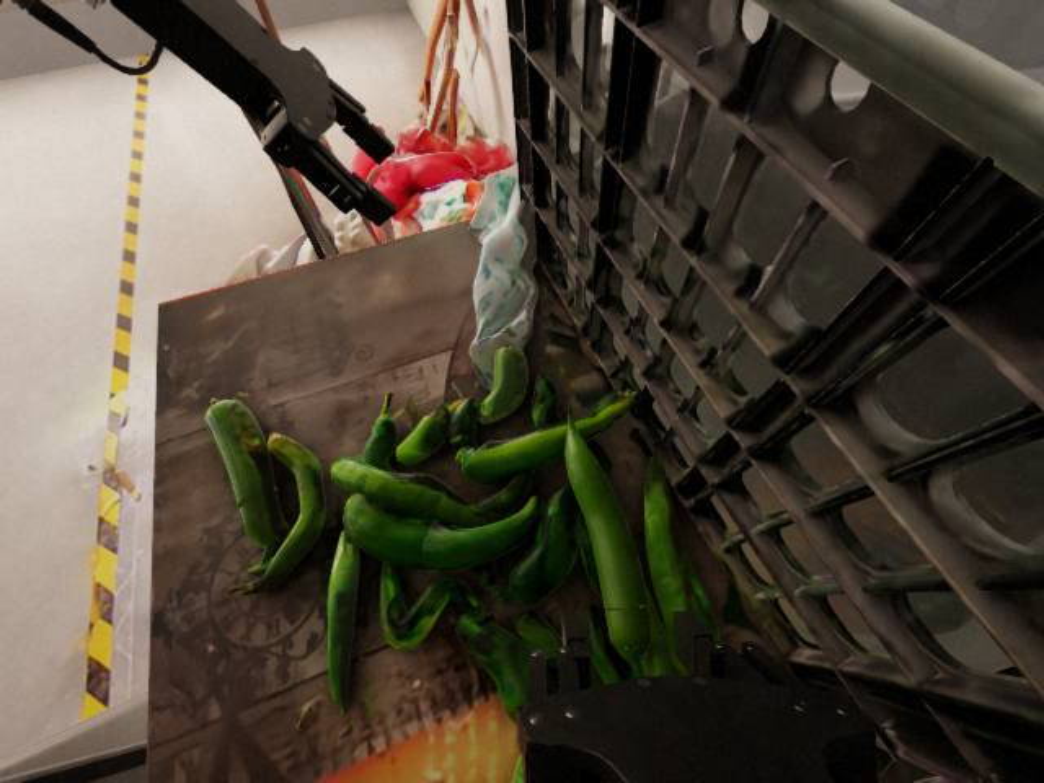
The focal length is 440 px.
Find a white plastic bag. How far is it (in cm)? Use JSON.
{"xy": [503, 312], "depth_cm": 37.1}
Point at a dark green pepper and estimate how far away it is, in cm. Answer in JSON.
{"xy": [550, 547], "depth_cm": 26.7}
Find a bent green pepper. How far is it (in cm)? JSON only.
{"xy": [276, 571], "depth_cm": 27.7}
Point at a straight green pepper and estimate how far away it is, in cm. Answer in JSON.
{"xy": [238, 455], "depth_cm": 29.9}
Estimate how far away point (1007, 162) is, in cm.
7.4
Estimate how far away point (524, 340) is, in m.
0.354
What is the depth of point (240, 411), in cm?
32.1
